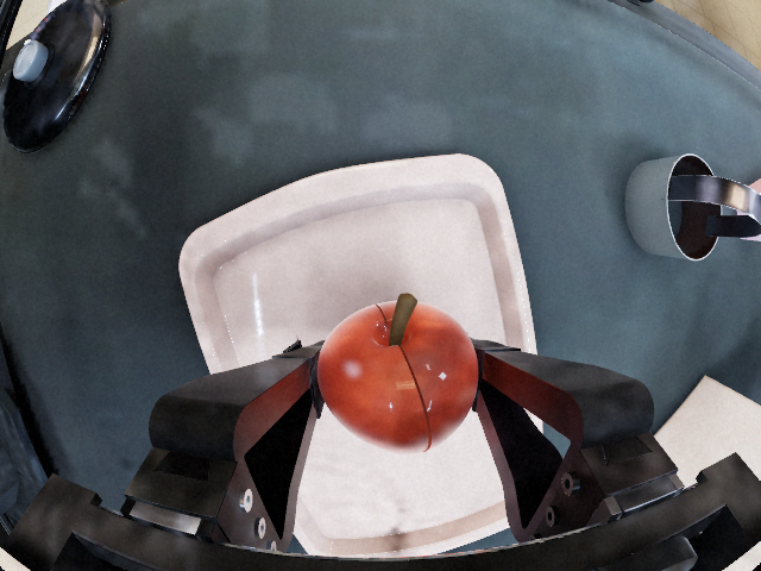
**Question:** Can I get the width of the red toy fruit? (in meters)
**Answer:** Somewhere near 0.048 m.

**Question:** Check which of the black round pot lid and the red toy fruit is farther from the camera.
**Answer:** The farther one is the black round pot lid.

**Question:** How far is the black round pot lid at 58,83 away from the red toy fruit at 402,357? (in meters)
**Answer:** It's about 0.238 m.

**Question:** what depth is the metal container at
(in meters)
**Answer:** Its depth is about 0.135 m.

